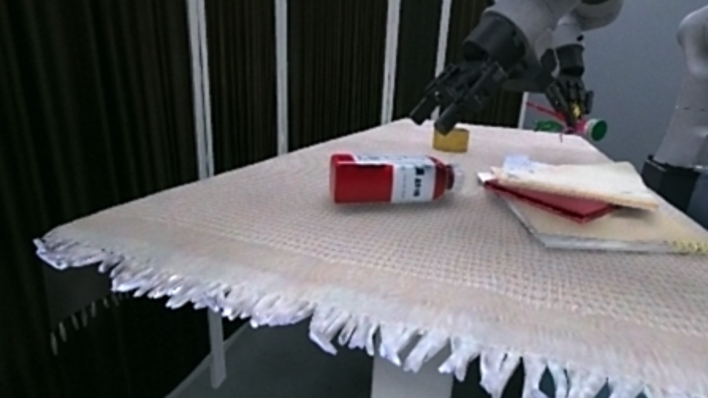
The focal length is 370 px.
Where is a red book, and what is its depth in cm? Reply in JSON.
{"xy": [593, 213], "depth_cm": 47.0}
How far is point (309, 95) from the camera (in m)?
1.354
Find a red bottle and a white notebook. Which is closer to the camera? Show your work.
Red bottle: pixel (368, 184), depth: about 47.1 cm
White notebook: pixel (556, 179), depth: about 56.2 cm
Depths: 47.1 < 56.2
Closer: red bottle
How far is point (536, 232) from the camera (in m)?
0.428
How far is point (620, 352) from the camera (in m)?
0.248
